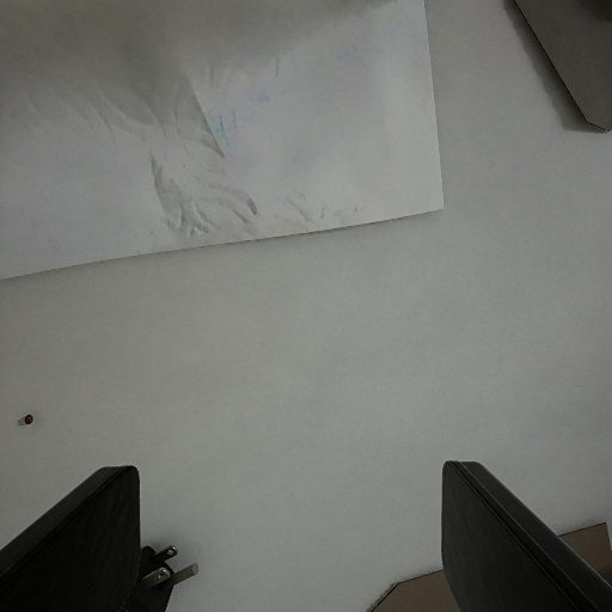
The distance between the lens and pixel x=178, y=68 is 13.7 cm.
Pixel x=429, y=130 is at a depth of 15.3 cm.
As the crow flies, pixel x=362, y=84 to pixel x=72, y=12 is 11.4 cm.
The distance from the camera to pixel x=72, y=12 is 12.9 cm.
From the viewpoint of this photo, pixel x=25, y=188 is 13.8 cm away.
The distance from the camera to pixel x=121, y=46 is 13.3 cm.
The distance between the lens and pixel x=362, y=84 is 14.5 cm.
